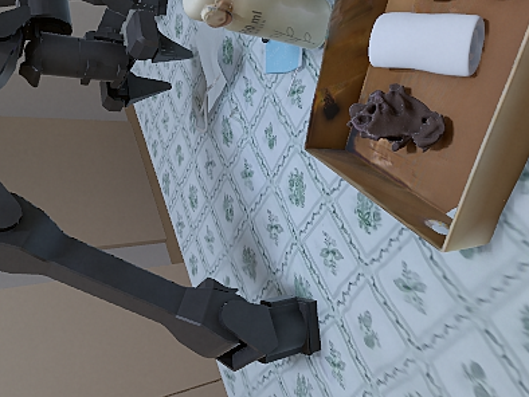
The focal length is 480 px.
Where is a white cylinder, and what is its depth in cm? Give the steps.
Location: (437, 50)
Edge pixels: (370, 39), (483, 46)
Apparent size = sqrt((483 - 370)**2 + (46 - 39)**2) = 113 px
True size ~ 11.2 cm
Distance from the camera = focal length * true size / apparent size = 480 * 11.2 / 113 = 47.6 cm
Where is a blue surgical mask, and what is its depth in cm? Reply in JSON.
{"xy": [273, 58], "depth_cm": 70.6}
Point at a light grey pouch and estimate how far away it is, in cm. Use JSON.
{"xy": [210, 39], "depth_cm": 83.8}
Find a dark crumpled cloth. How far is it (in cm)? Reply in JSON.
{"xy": [395, 113], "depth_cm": 48.3}
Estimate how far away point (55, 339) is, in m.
1.451
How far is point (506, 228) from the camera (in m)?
0.407
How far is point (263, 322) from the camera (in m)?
0.558
